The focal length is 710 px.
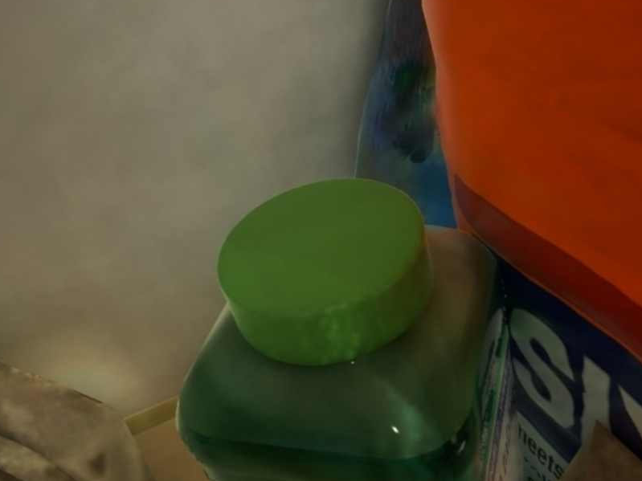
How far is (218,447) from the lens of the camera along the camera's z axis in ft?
0.626

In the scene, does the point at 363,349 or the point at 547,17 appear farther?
the point at 363,349

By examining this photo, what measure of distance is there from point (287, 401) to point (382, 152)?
0.185 meters

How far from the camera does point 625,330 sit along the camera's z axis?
0.554ft

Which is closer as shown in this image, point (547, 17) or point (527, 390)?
point (547, 17)

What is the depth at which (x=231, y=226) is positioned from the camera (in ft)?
1.316

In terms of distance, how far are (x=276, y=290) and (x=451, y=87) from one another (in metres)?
0.074

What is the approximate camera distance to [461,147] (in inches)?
7.93

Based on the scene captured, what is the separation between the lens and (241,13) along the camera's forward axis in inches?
13.35

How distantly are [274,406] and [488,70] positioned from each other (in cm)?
10.1

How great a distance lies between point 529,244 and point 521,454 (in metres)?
0.116

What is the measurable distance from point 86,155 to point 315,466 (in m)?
0.230

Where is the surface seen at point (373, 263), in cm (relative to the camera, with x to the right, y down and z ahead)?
(1.3, 0.6, 17.9)

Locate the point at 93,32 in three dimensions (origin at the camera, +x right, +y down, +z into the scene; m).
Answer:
(-0.102, -0.094, 0.324)

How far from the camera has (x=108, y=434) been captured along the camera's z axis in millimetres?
319

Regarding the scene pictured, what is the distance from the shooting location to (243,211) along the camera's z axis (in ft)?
1.307

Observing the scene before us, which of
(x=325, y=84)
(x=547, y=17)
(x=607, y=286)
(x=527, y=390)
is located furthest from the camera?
(x=325, y=84)

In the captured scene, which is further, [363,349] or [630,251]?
[363,349]

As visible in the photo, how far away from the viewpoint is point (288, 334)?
17.7 cm

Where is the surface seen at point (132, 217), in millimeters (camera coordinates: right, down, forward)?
(-100, -12, 379)

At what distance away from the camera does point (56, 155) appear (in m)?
0.350

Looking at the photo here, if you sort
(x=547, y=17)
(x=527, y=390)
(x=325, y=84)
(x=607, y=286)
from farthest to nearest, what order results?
(x=325, y=84), (x=527, y=390), (x=607, y=286), (x=547, y=17)

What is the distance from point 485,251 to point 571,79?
8.0 centimetres
